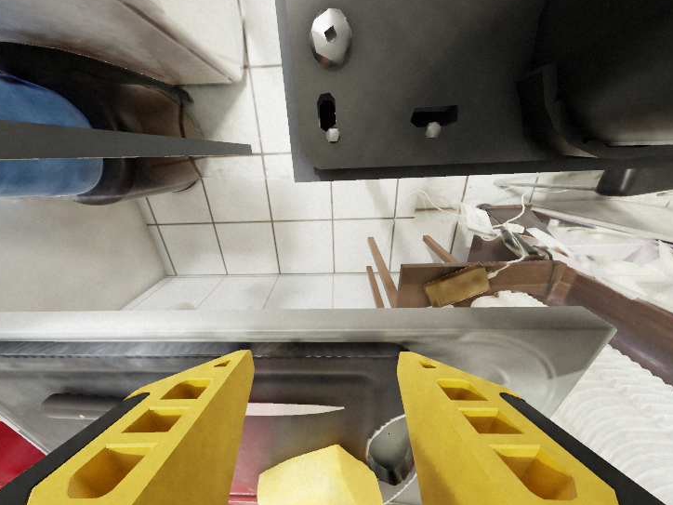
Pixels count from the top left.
How far away from the viewer does the yellowish-brown block @ (436, 294) sit, in cm? Reply in plain English. Answer: It's about 51.4 centimetres away.
How far does point (542, 185) lie from the point of view of this shot, in cm? Reply in plain English. Answer: Approximately 82.5 centimetres.
i need the depth for point (79, 394)
I need it in cm. Reply in plain English. Answer: About 14.2 centimetres from the camera.
